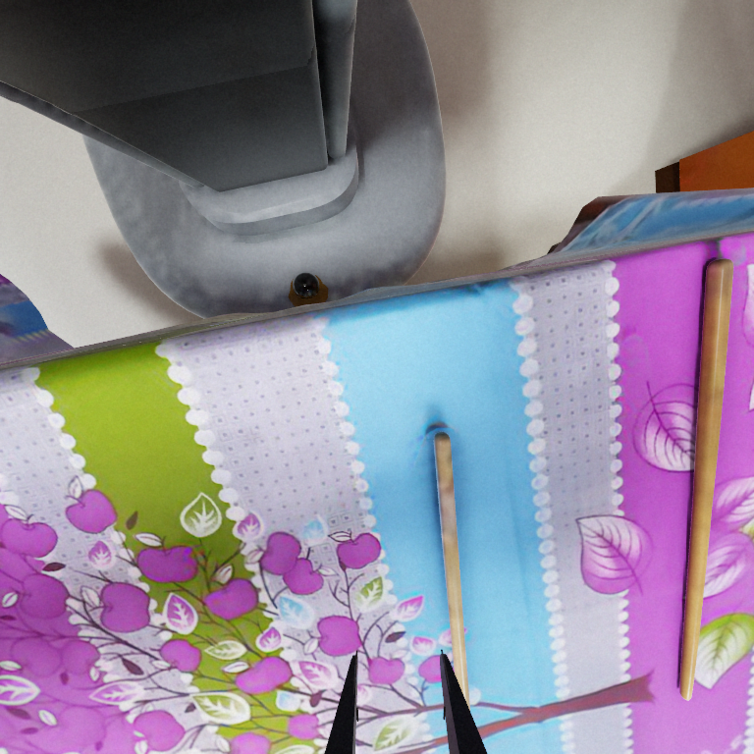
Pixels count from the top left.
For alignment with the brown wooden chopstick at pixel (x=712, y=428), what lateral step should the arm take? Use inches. 5.4 in to the right
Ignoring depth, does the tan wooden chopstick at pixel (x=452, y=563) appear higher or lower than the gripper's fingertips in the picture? Higher
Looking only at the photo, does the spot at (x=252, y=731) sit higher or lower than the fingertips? Lower
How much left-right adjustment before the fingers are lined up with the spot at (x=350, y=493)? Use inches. 0.7 in to the left
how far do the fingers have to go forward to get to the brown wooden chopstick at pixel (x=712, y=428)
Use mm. About 61 mm
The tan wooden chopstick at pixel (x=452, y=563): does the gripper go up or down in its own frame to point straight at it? Down
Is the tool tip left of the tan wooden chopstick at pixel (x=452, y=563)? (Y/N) Y
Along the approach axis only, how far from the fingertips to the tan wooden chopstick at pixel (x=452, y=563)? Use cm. About 4.7 cm
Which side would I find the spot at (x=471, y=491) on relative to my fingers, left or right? Right
